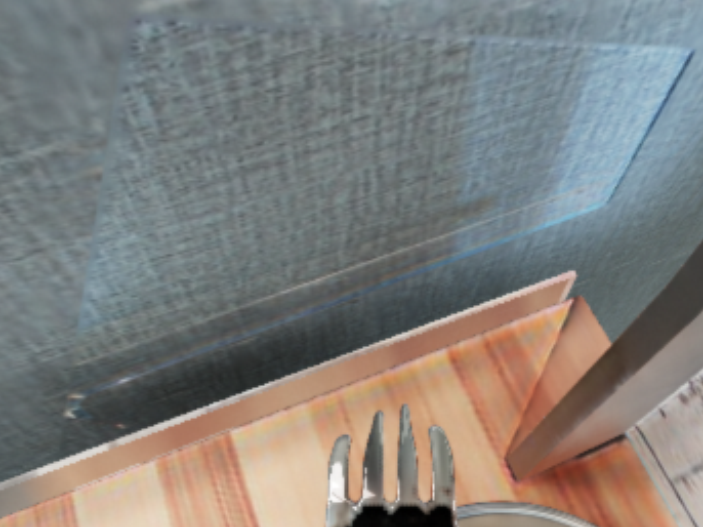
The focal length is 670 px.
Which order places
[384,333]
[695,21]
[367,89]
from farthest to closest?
[384,333] → [695,21] → [367,89]

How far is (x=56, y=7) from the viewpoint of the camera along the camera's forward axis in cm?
16.8

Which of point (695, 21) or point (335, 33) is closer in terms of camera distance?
point (335, 33)

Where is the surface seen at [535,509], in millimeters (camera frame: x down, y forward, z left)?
(74, 195, -56)

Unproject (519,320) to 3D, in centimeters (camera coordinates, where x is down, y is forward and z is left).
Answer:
(2.4, 28.0, -7.2)

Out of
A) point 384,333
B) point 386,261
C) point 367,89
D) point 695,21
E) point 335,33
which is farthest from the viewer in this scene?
point 384,333

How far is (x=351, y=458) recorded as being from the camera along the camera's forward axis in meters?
0.256

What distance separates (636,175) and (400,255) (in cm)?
13.9

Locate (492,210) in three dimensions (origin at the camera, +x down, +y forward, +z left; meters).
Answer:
(-0.026, 0.332, -0.071)

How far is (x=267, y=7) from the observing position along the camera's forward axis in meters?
0.189

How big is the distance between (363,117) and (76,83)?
3.72 inches

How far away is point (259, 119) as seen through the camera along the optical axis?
0.733ft

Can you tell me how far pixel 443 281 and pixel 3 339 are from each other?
219 mm

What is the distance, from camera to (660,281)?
539mm

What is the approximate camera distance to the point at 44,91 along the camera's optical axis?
0.186 meters

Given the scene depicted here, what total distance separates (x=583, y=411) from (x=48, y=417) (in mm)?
277

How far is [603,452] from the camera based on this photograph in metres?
0.251

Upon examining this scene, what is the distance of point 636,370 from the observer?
12.9 centimetres

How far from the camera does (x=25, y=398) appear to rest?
318 mm

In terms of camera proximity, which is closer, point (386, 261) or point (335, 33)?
point (335, 33)

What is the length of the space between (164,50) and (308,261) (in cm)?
13.6

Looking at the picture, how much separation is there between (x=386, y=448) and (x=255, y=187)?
111 millimetres

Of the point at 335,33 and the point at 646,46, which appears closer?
the point at 335,33
